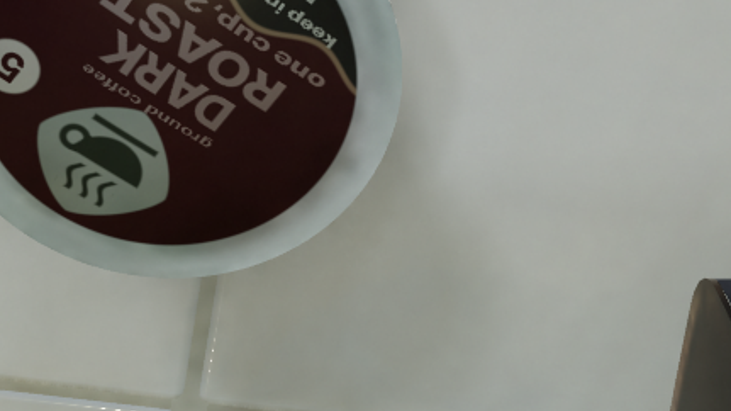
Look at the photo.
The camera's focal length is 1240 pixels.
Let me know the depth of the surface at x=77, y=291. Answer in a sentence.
The camera is separated from the surface at x=77, y=291 by 199 millimeters.

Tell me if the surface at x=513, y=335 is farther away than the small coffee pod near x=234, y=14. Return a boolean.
true

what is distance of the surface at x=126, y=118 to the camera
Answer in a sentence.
The surface at x=126, y=118 has a depth from the camera of 130 millimeters.

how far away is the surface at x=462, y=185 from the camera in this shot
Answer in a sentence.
The distance from the camera to the surface at x=462, y=185 is 192 millimeters.

